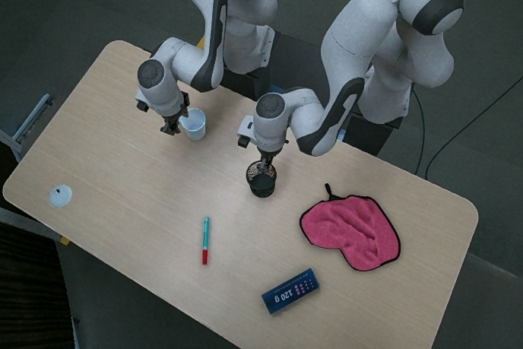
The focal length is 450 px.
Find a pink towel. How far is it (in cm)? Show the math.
Position in the image: (337, 220)
Opposite edges: (313, 204), (399, 255)
Span in pixels = sqrt((399 - 313)^2 + (255 - 204)^2) = 100 px
True span ≈ 28.6 cm
Depth = focal length * true span / span in pixels = 450 * 28.6 / 100 = 128.7 cm
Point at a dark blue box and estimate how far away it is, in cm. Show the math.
Position in the image: (289, 296)
Opposite edges: (265, 304), (316, 276)
Span in pixels = sqrt((316 - 265)^2 + (304 - 276)^2) = 58 px
True span ≈ 16.5 cm
Depth = focal length * true span / span in pixels = 450 * 16.5 / 58 = 128.0 cm
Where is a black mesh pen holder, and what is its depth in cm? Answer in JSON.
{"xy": [257, 185], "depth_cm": 145.9}
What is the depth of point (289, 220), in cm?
141.1
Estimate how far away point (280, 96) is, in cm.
110.1
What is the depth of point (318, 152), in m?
1.106
